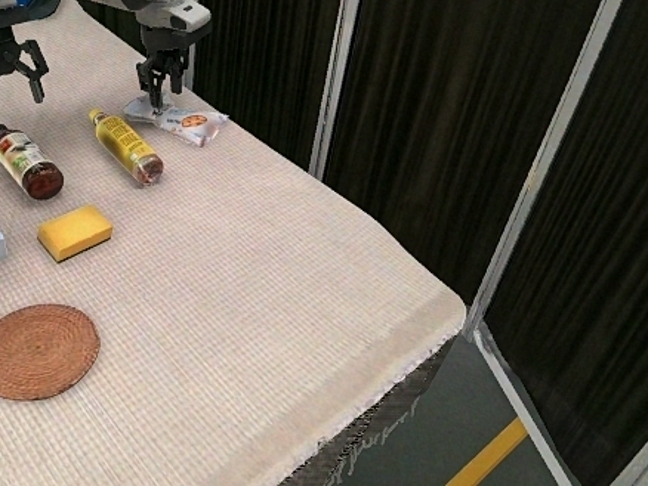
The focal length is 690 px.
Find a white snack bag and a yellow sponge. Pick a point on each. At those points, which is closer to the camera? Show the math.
White snack bag: pixel (173, 120), depth ≈ 133.6 cm
Yellow sponge: pixel (71, 231), depth ≈ 105.7 cm
Depths: 105.7 < 133.6
Closer: yellow sponge
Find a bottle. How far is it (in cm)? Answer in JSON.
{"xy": [107, 126], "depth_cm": 123.8}
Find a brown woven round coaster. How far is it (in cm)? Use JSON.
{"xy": [40, 350], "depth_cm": 90.8}
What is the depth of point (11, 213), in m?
1.112
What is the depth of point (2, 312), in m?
0.957
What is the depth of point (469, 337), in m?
1.944
